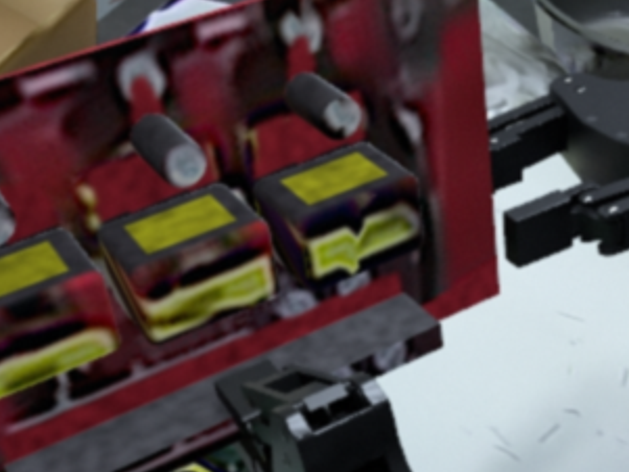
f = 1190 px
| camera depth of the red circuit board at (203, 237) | 30 centimetres. |
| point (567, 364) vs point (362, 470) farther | Point (567, 364). |
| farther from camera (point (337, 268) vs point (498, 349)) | Point (498, 349). |
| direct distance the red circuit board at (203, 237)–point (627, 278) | 40 centimetres. |
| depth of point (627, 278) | 64 centimetres. |
